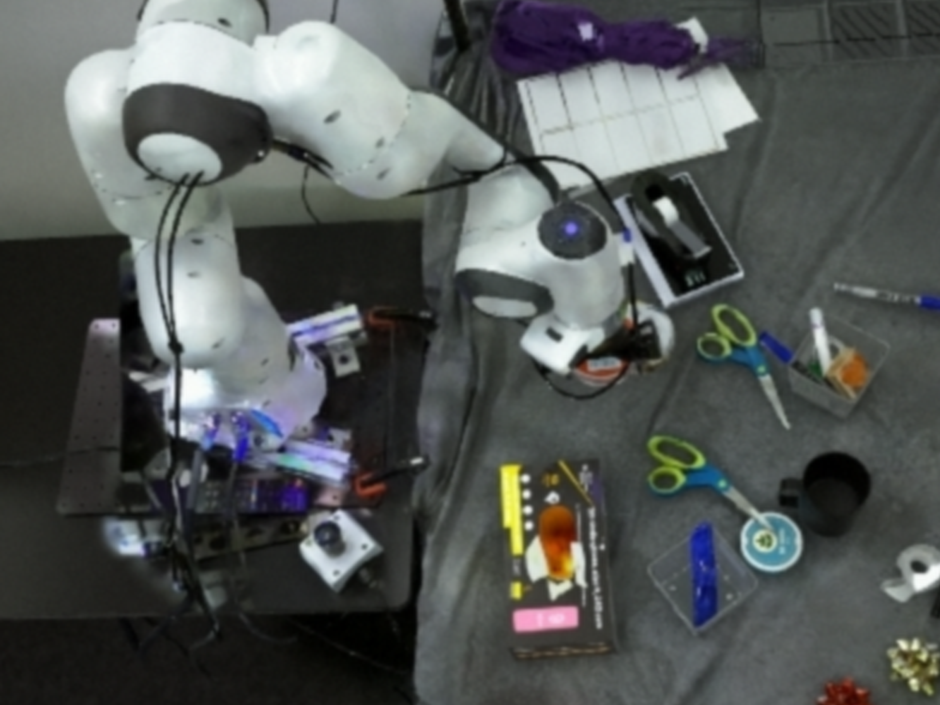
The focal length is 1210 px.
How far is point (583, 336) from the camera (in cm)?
134.3
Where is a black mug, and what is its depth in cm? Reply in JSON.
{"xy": [838, 502], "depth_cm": 153.4}
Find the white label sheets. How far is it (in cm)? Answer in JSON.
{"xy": [634, 121], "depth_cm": 184.2}
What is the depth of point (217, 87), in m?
0.995
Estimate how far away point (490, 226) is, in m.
1.285
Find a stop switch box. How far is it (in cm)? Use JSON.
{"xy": [339, 535], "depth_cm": 150.9}
